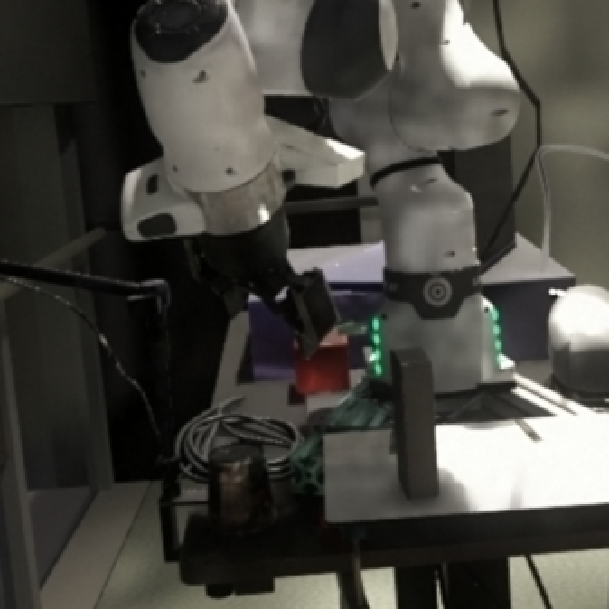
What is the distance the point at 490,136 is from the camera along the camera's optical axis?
1.133 metres

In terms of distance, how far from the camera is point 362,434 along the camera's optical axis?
1.092 metres

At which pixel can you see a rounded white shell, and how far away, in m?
[590,317], 1.332 m

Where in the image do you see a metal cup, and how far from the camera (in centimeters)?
(234, 488), 101.8 centimeters

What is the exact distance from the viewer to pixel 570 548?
3.185ft

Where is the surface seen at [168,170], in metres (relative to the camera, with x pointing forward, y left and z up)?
(0.788, 0.103, 0.103)

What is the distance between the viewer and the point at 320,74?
0.766 metres

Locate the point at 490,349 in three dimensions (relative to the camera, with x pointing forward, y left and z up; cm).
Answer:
(124.8, -22.3, -5.3)

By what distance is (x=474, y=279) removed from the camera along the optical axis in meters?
1.223

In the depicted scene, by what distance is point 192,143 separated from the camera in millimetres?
740

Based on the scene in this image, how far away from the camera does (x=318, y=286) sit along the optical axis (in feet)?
2.816

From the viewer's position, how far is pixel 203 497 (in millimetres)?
1107

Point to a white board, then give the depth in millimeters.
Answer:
(573,458), 994 millimeters

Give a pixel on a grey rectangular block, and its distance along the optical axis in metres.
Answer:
(416, 470), 0.926 metres
